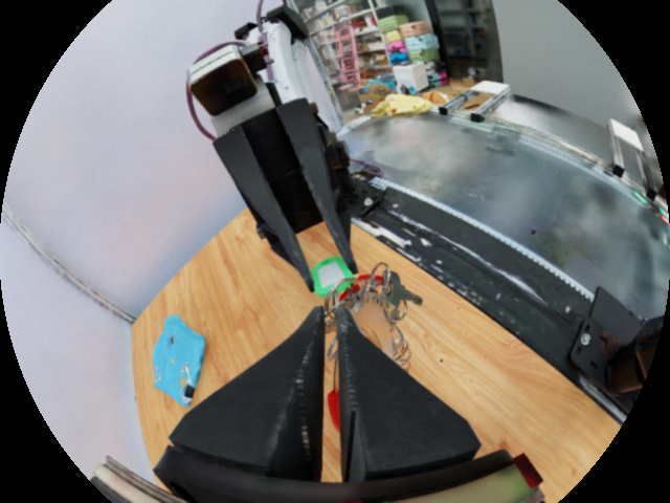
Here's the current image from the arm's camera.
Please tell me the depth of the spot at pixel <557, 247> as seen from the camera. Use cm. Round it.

25 cm

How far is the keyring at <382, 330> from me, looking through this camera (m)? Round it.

0.16 m

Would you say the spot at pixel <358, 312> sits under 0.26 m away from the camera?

Yes

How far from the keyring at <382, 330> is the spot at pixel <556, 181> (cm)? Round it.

50 cm

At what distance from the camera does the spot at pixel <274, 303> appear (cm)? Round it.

39 cm

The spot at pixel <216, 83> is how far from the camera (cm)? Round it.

11 cm

